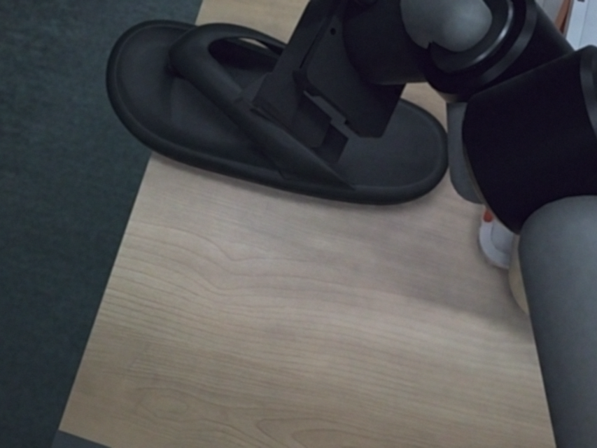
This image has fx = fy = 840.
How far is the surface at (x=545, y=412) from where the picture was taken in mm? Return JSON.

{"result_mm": 637}

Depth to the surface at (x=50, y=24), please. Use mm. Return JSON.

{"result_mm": 1407}

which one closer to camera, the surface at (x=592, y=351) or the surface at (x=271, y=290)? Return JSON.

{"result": "surface at (x=592, y=351)"}

